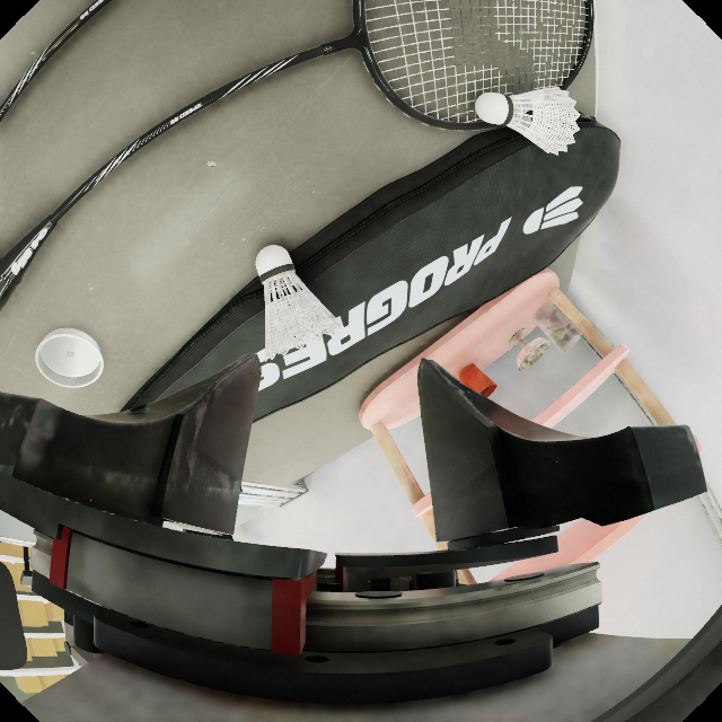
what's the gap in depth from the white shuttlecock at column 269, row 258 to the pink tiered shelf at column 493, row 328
by 10.0 inches
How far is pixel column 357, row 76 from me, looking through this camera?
That's 6.4 inches.
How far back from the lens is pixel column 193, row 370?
Somewhere near 11.1 inches.
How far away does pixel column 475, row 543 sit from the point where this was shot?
Somewhere near 3.5 inches.
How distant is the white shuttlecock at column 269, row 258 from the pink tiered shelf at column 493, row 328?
14.6 inches or so.
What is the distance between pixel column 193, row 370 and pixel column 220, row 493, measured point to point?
I get 8.5 inches.
